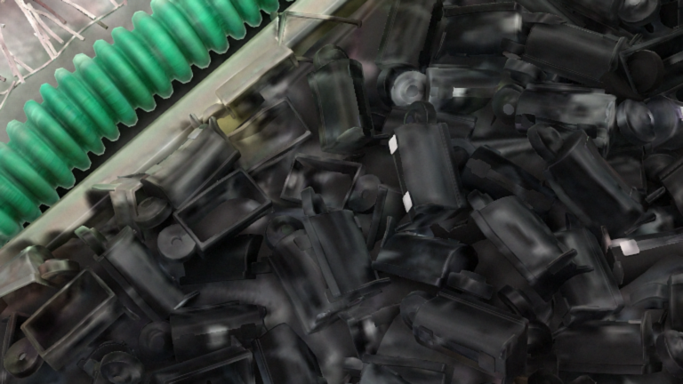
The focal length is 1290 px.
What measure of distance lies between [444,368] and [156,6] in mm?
154

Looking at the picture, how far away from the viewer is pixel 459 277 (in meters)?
0.33

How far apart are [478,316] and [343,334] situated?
0.05 meters

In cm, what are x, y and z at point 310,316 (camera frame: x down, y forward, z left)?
(3.4, 35.1, 0.8)

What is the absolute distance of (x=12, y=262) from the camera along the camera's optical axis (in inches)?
14.87

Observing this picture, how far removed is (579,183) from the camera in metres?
0.34

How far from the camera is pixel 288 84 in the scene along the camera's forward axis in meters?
0.40

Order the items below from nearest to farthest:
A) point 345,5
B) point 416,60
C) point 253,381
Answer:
point 253,381 → point 416,60 → point 345,5

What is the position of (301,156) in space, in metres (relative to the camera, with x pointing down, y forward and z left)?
(-0.011, 0.387, 0.012)

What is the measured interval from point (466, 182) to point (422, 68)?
1.75 inches

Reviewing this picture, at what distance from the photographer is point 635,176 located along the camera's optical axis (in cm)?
34.7

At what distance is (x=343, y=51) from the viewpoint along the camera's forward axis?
39.8cm

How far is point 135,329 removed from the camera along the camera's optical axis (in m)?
0.38

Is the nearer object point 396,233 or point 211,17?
point 396,233

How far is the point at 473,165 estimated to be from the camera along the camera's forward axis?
353 mm

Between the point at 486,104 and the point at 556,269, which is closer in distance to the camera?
the point at 556,269

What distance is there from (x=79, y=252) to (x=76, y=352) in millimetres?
34
